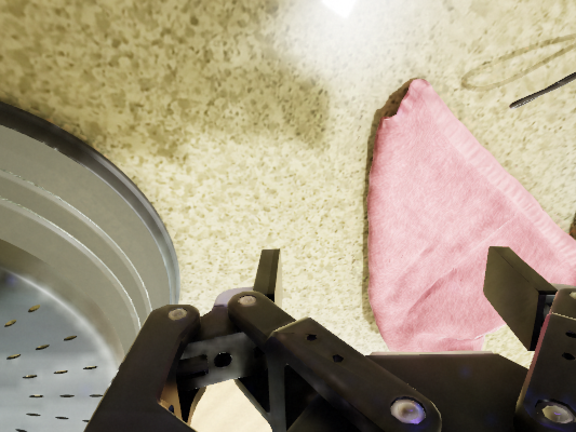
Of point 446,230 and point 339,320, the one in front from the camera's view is point 446,230.
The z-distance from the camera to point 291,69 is 237 mm.
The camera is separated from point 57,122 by 234 mm.
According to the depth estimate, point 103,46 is 217 mm from the camera.
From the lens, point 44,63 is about 217 mm away.
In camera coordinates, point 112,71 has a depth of 224 mm.
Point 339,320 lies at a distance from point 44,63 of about 279 mm.
